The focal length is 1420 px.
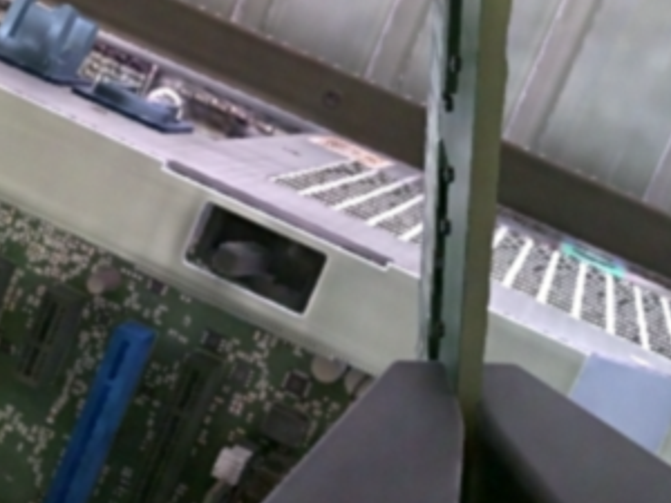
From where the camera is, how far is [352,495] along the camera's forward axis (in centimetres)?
7.8

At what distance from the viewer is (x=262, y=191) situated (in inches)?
8.65

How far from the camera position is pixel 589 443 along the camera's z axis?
0.287ft

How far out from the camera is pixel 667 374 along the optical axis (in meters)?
0.212

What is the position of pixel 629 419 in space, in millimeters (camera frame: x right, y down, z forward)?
(43, 25, 210)

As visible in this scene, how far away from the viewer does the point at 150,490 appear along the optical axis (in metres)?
0.363

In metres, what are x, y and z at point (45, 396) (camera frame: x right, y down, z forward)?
(-0.077, 0.039, 0.377)

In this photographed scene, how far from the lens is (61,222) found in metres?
0.213

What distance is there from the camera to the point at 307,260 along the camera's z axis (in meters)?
0.215

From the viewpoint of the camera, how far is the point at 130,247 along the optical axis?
21.2 centimetres

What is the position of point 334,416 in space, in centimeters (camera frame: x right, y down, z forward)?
(0.0, 4.2, 36.3)

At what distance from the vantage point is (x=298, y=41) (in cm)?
38.1

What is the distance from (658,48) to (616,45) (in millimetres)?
11
